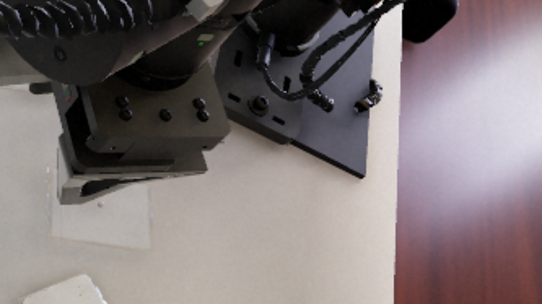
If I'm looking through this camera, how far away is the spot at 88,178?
Around 364 mm.
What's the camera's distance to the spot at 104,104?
Maybe 344 mm.
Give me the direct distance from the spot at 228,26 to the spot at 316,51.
I get 223 mm.
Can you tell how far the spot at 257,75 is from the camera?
It's 584 mm away.
